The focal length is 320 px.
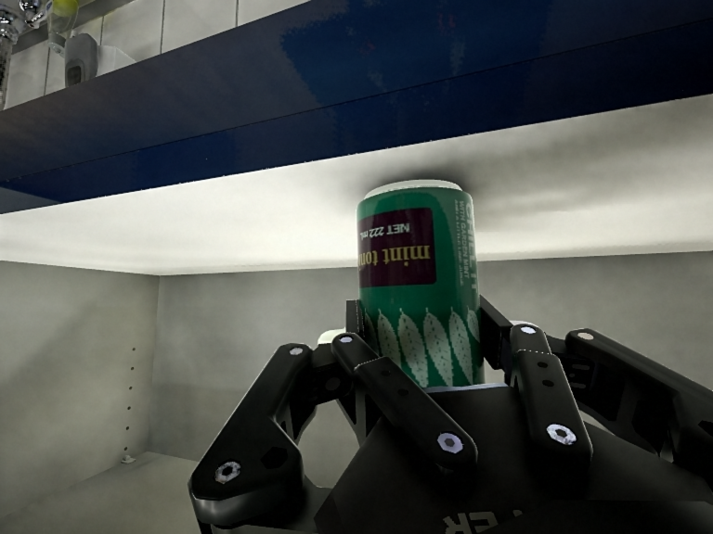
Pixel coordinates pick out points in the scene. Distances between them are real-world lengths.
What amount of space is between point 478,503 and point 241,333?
50.6 centimetres

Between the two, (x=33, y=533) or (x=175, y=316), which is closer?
(x=33, y=533)

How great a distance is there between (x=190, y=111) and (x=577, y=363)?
19.6 cm

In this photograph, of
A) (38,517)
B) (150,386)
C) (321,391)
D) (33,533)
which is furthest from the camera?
(150,386)

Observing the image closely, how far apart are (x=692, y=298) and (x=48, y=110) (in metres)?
0.57

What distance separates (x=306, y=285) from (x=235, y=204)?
318 millimetres

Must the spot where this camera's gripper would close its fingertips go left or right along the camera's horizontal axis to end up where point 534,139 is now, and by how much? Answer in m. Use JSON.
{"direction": "right", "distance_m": 0.031}

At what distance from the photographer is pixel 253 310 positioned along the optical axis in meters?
0.52

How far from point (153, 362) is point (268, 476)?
2.059 ft

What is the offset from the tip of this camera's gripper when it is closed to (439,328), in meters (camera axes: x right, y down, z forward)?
(0.004, 0.001, -0.045)

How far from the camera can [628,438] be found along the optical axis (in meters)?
0.10

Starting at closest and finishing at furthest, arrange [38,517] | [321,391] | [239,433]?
[239,433], [321,391], [38,517]

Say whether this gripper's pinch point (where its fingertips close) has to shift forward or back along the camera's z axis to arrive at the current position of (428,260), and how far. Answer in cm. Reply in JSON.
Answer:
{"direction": "back", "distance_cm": 4.2}

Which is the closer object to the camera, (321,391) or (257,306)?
(321,391)

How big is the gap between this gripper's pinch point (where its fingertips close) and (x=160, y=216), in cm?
16.7

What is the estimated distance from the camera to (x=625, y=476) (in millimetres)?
68

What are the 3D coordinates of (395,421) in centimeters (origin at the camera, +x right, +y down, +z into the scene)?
(1.0, 3.9, 8.1)

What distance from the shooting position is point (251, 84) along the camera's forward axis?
0.14m

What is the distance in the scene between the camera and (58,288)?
17.61 inches

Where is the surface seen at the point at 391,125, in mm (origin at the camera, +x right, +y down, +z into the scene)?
(13, -51, 116)

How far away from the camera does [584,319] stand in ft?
1.20

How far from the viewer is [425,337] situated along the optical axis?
12.8cm

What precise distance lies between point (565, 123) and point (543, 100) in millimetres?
10

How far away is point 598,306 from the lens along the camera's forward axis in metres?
0.36

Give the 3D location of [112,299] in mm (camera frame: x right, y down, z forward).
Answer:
(-393, 53, 514)

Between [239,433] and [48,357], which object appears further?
[48,357]

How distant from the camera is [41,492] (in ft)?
1.38
